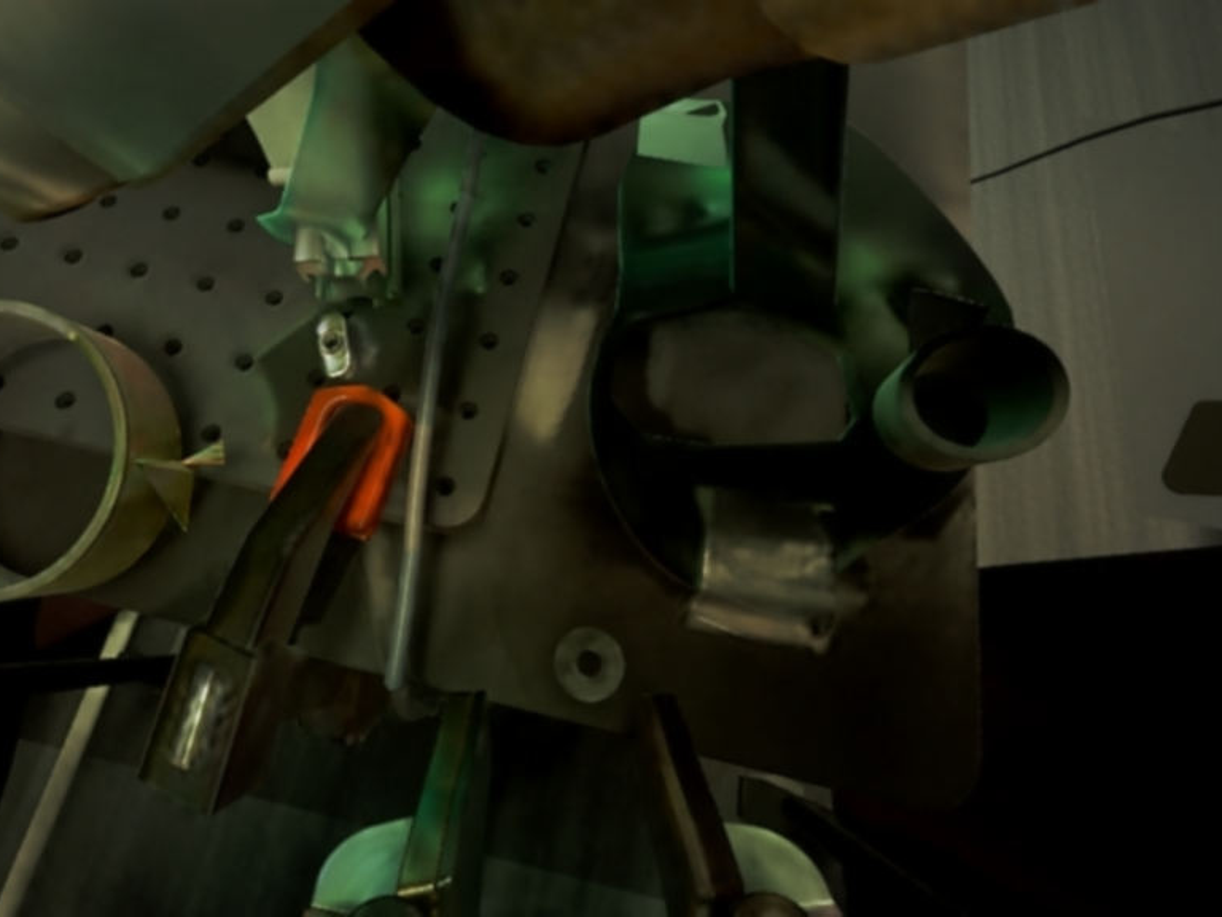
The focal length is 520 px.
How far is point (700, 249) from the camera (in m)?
0.188
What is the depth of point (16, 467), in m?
0.172
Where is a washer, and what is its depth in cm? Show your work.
Pixel: (600, 688)
Edges: (553, 663), (623, 663)
Size in the image = 623 - 553 = 70 px
Actual size ~ 2.0 cm
Depth = focal length * actual size / size in the image = 520 * 2.0 / 70 = 14.9 cm
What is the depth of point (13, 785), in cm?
88.7
